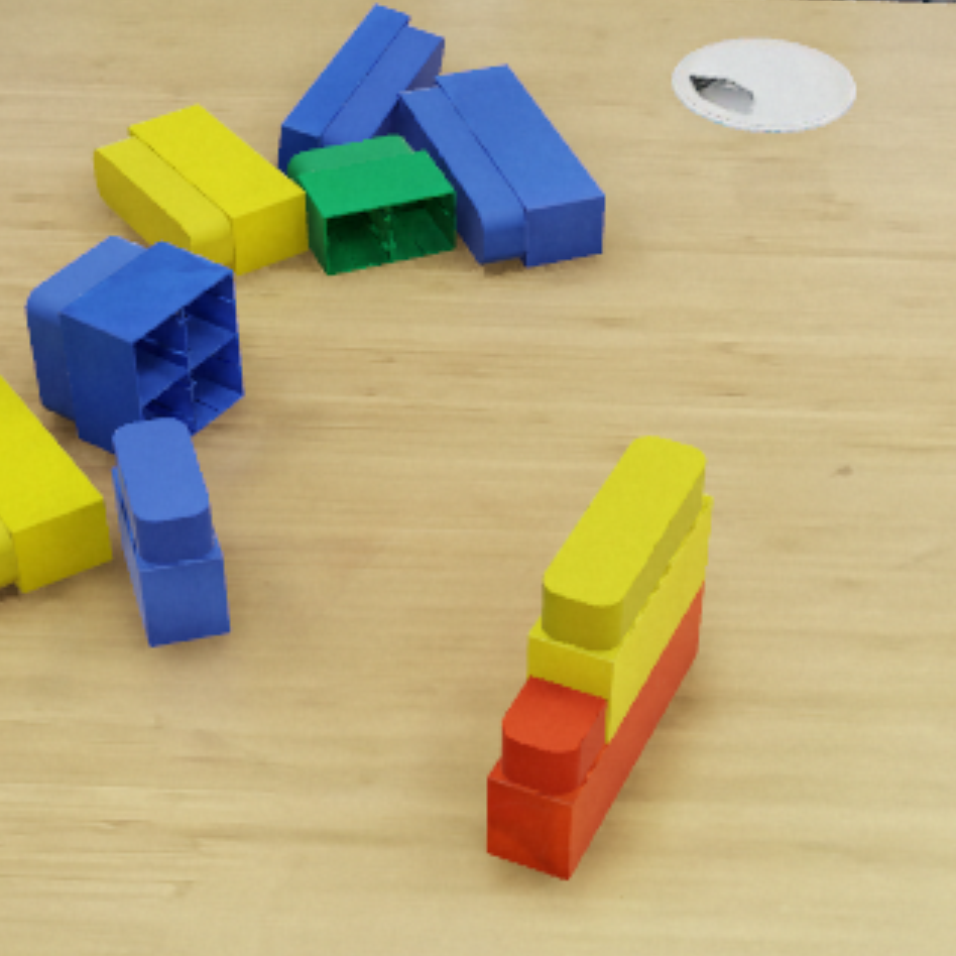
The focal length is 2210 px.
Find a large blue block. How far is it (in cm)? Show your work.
Pixel: (149, 304)
Edges: (33, 357), (238, 323)
Size in the image = sqrt((238 - 33)**2 + (357 - 323)**2) = 208 px
True size ~ 8.4 cm
Depth = focal length * true size / size in the image = 2210 * 8.4 / 208 = 89.2 cm
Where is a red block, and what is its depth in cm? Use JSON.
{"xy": [524, 788], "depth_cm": 73.3}
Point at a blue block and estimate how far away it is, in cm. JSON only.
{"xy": [506, 137], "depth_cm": 103.2}
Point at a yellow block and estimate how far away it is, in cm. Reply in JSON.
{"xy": [207, 201], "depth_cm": 99.0}
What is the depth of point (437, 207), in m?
1.03
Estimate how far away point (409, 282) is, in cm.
100.3
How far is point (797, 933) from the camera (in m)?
0.74
